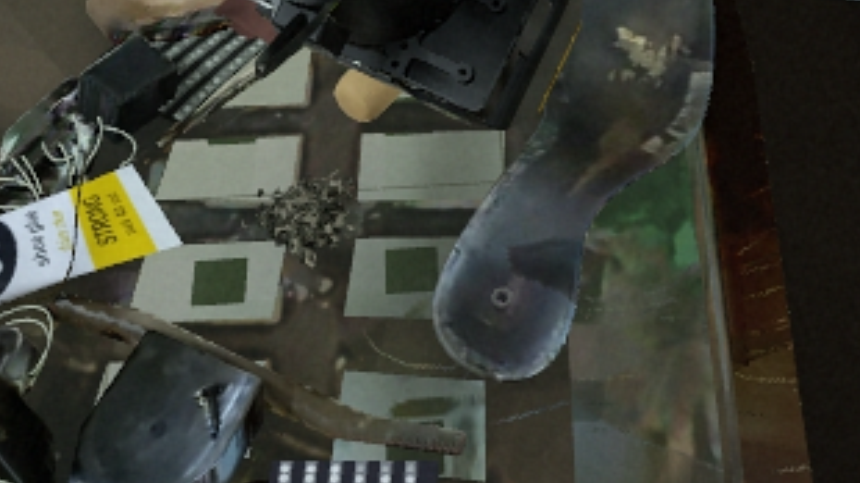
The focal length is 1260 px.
the brown strip at (450, 439) depth from viewpoint ... 18 inches
depth order the translucent shoe sole at (658, 51) vs the yellow glue tube at (29, 262) - farther ... the translucent shoe sole
